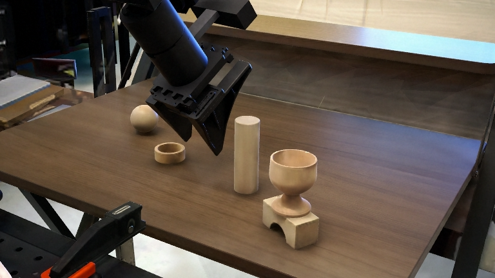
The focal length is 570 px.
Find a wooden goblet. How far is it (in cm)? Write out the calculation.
Location: (296, 165)
Opposite edges: (293, 149), (293, 218)
Span in the image = 218 - 149 = 69 px
True span: about 7.1 cm
Depth = focal length * true span / span in the image = 570 * 7.1 / 69 = 58.7 cm
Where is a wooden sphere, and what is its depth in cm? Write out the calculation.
Location: (139, 117)
Opposite edges: (134, 109), (153, 128)
Span in the image = sqrt((153 - 134)^2 + (128 - 109)^2) = 27 px
True span: about 4.1 cm
Depth = focal length * true span / span in the image = 570 * 4.1 / 27 = 86.6 cm
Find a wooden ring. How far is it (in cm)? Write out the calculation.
Location: (165, 156)
Opposite edges: (154, 153), (184, 153)
Span in the image = 184 - 154 = 30 px
True span: about 4.0 cm
Depth = focal length * true span / span in the image = 570 * 4.0 / 30 = 76.0 cm
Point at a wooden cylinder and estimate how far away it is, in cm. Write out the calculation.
Location: (243, 131)
Opposite edges: (246, 194), (247, 115)
Span in the image = sqrt((247 - 246)^2 + (194 - 115)^2) = 79 px
True span: about 9.4 cm
Depth = focal length * true span / span in the image = 570 * 9.4 / 79 = 67.8 cm
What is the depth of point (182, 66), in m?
0.66
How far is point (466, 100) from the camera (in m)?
0.88
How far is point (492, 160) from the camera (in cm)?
81.4
